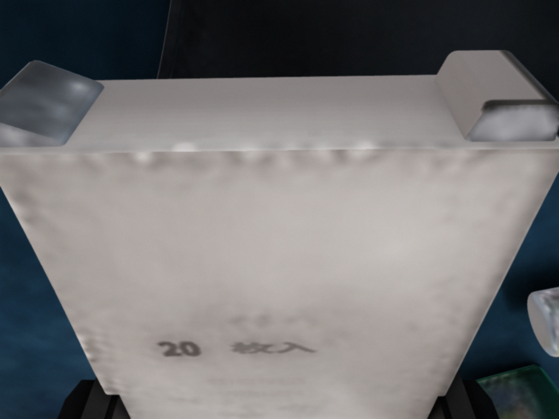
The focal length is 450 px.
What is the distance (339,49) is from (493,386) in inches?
9.29

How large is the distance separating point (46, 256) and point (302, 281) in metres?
0.041

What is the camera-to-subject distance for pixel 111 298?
78 mm

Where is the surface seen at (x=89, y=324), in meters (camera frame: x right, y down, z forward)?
(-0.035, 0.021, 0.083)

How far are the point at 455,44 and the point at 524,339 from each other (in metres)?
0.203

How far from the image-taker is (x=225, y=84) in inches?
2.84

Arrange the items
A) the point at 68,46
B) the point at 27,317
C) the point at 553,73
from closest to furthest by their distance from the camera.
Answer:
1. the point at 553,73
2. the point at 68,46
3. the point at 27,317

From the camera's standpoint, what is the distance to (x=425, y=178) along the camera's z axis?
0.060m

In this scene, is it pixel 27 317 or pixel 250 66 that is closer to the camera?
pixel 250 66

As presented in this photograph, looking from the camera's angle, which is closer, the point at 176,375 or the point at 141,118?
the point at 141,118

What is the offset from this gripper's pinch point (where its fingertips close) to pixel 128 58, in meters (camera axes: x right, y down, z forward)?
(-0.051, -0.094, 0.036)

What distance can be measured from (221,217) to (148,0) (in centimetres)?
10.8

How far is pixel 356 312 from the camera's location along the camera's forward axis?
80 millimetres

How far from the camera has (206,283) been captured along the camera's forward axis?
75 millimetres

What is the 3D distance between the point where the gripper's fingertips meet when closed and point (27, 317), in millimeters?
175

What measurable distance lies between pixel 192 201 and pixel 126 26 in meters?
0.110

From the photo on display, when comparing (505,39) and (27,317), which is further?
(27,317)

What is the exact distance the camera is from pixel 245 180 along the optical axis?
0.199 ft

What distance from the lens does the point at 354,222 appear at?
66mm

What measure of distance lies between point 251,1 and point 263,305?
0.229 ft

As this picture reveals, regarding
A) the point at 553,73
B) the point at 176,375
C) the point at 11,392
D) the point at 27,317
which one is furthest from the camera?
the point at 11,392

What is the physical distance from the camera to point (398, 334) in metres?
0.084

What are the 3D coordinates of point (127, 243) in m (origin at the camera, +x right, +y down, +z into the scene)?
(-0.023, 0.005, 0.069)

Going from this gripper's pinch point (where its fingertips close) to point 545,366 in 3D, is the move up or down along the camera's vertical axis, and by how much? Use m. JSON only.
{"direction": "down", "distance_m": 0.051}

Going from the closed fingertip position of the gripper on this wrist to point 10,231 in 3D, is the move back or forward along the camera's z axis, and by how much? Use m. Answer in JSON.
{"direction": "forward", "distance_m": 0.081}

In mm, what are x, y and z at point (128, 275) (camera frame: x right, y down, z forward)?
(-25, 11, 74)

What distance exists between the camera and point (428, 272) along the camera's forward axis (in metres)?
0.073
